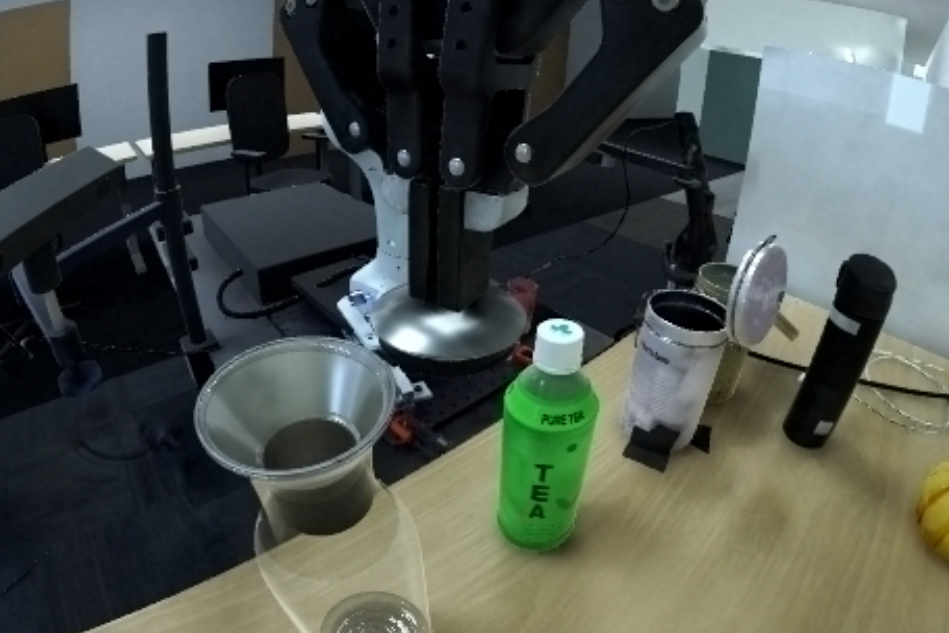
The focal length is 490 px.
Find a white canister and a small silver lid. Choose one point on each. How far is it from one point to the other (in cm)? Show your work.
White canister: at (664, 413), depth ≈ 46.0 cm
Small silver lid: at (429, 346), depth ≈ 13.2 cm
Gap across the image ≈ 20.7 cm
Depth gap = 46.0 - 13.2 = 32.8 cm
Total distance = sqrt(gap across the image^2 + depth gap^2) = sqrt(20.7^2 + 32.8^2) = 38.8 cm
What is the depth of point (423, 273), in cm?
13.9
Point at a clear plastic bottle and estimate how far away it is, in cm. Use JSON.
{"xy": [327, 554], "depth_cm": 16.7}
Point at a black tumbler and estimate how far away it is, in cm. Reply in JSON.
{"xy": [835, 361], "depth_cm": 44.0}
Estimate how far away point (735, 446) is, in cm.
49.1
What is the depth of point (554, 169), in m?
0.11
